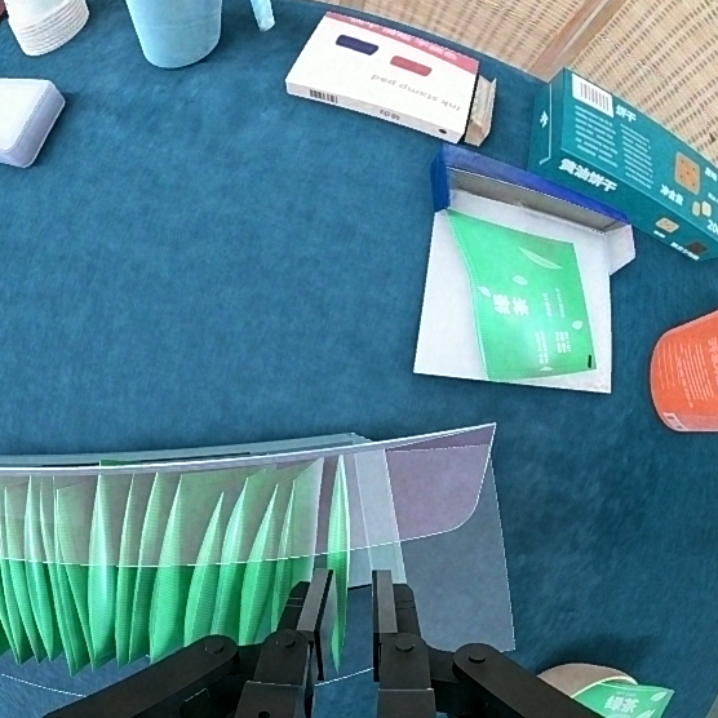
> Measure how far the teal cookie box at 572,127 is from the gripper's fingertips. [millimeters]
309
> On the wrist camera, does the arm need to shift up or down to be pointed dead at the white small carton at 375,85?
up
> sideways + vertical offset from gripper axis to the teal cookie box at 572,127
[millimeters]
right: 147, then up: 237
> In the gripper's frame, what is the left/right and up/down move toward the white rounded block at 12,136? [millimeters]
left: 245, then up: 231
